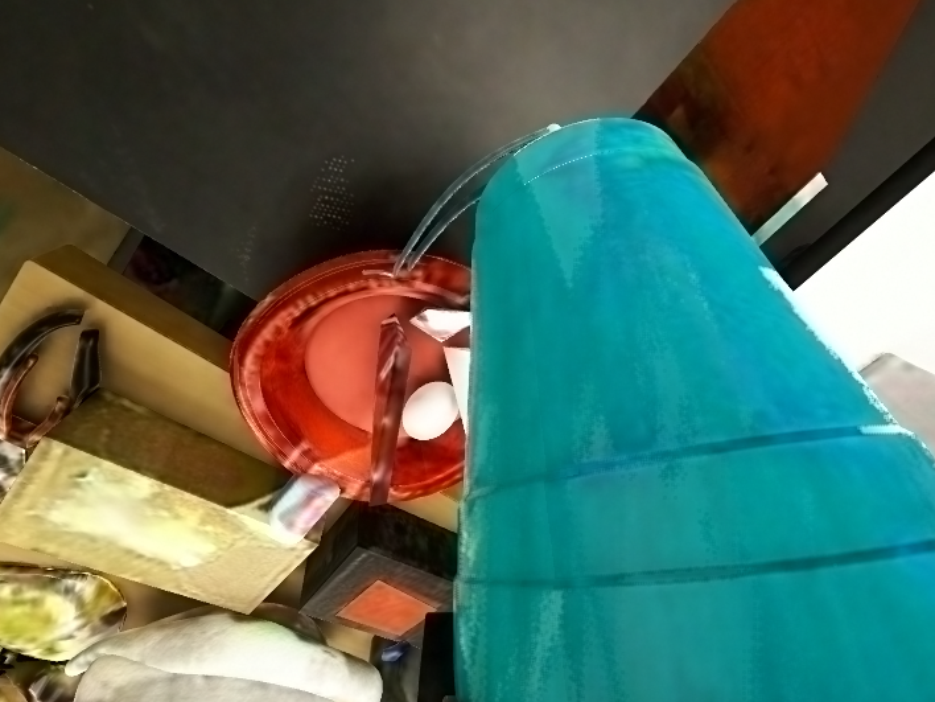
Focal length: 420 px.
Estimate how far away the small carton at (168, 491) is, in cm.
25.9
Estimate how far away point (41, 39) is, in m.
0.19
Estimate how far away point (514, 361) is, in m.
0.08
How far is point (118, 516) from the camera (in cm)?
23.9
